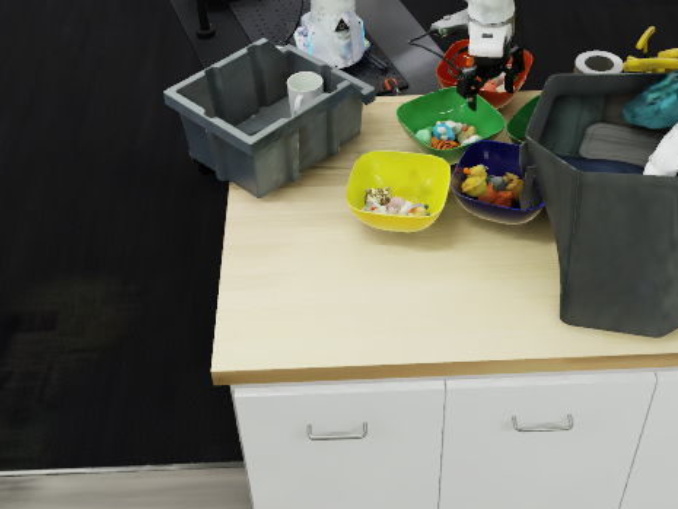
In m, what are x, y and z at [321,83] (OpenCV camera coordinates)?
(-0.038, -0.373, 2.140)

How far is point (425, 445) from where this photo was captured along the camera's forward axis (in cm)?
181.9

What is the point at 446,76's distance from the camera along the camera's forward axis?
2246 millimetres

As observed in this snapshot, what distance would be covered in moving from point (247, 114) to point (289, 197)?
284 mm

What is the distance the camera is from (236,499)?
8.261 ft

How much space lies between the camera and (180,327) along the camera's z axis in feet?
9.731

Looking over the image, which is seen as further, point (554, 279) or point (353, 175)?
point (353, 175)

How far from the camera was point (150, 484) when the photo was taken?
2.561m

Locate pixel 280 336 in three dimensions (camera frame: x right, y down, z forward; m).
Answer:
(-0.104, 0.146, 1.743)

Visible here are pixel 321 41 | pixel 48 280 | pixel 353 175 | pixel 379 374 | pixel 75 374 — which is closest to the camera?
pixel 379 374

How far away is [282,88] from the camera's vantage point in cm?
224.3

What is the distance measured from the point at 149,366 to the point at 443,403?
1348 mm

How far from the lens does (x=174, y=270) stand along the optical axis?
123.94 inches

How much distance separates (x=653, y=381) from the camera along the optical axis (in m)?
1.701

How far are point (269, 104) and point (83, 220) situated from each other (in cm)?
133.5

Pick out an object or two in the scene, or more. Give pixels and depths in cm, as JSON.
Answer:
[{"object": "dark grey container", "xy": [646, 200], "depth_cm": 157.4}, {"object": "grey tub", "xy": [260, 66], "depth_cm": 217.1}, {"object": "yellow bowl", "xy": [401, 172], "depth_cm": 200.0}]

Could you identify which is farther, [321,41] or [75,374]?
[75,374]

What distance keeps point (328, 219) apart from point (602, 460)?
28.10 inches
